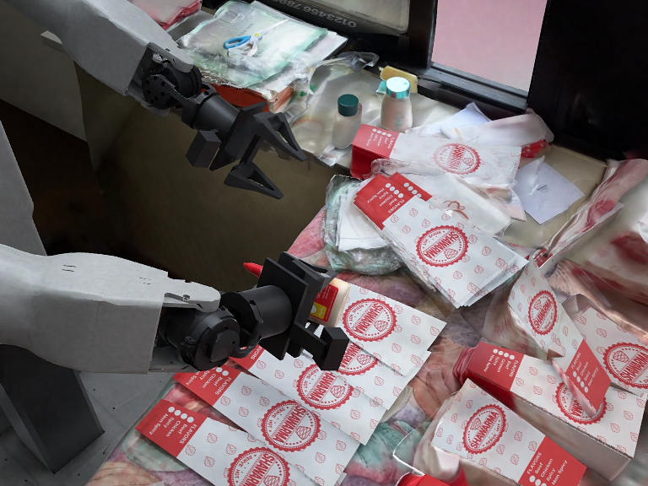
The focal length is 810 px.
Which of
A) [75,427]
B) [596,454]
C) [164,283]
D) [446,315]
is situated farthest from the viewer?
[75,427]

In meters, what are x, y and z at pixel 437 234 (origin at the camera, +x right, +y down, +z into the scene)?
(0.171, -0.013, 1.221)

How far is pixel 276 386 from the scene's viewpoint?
1.09 meters

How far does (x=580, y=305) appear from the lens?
3.603 feet

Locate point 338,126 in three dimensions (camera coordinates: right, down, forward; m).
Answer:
(0.025, -0.200, 1.392)

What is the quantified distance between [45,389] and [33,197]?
1.15 metres

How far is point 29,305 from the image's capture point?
76.9 cm

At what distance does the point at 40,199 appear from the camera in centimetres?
240.2

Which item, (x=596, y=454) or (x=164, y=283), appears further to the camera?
(x=596, y=454)

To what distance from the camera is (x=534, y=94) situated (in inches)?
54.32

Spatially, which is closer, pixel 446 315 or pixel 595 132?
pixel 446 315

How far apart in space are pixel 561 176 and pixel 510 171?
106 millimetres

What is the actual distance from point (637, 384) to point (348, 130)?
2.111ft

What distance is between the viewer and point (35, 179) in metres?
2.46

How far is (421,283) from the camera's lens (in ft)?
3.97

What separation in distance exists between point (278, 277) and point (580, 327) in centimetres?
41.9

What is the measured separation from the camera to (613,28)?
48.08 inches
